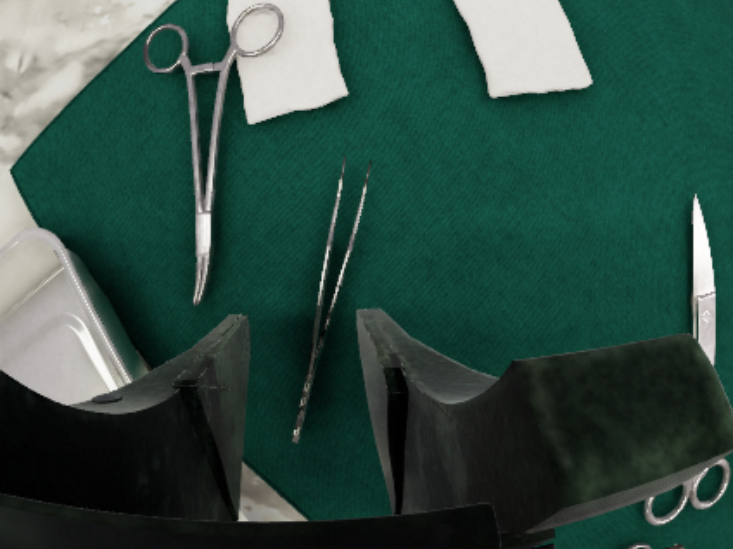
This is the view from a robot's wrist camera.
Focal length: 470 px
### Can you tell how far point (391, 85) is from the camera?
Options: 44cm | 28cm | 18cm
18cm

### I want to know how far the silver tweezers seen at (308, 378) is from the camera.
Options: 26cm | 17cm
17cm

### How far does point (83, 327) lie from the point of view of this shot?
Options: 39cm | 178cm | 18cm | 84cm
18cm

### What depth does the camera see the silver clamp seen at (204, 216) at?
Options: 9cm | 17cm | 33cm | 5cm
17cm

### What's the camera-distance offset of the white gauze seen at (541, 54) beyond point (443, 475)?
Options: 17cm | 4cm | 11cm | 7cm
11cm

